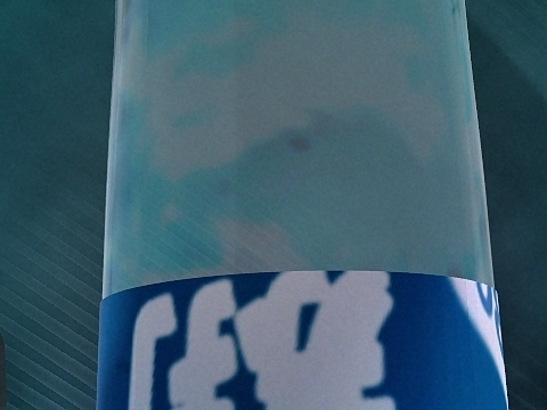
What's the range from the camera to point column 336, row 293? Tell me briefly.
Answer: Point column 336, row 293 sits 0.095 m from the camera.
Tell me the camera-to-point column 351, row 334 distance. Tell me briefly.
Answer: In camera coordinates, point column 351, row 334 has a depth of 0.094 m.
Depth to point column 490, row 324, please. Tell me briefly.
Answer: The distance from the camera to point column 490, row 324 is 0.107 m.
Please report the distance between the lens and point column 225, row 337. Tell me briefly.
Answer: The camera is separated from point column 225, row 337 by 0.095 m.
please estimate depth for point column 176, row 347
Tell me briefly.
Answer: The z-distance from the camera to point column 176, row 347 is 0.097 m.
